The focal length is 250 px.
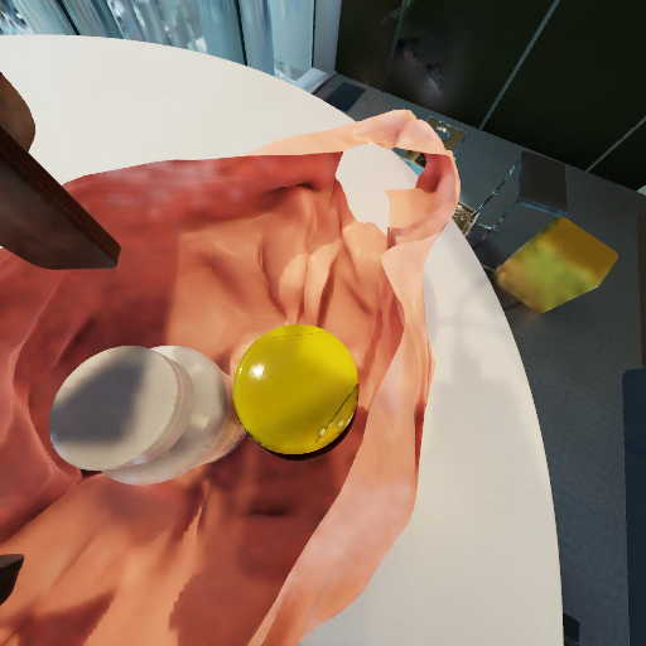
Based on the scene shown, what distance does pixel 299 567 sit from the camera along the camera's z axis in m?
0.061

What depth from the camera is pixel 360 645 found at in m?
0.134

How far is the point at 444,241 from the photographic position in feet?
0.818

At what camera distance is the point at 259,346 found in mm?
81

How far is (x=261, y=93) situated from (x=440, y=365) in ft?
1.285

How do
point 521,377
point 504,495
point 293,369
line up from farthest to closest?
1. point 521,377
2. point 504,495
3. point 293,369

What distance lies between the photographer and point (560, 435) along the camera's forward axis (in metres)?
1.243

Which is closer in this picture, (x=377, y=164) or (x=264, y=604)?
(x=264, y=604)

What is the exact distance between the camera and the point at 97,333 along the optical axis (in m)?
0.176

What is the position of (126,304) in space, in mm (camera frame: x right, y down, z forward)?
(-140, -13, 179)

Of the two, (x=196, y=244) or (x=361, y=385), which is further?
(x=361, y=385)

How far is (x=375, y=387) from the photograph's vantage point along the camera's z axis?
186mm

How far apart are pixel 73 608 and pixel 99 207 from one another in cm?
15.0

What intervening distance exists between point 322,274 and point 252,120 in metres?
0.260

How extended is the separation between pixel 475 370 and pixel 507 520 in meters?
0.097

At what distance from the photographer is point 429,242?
0.340 ft

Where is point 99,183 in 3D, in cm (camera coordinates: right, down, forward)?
(-8.7, -5.4, 9.7)
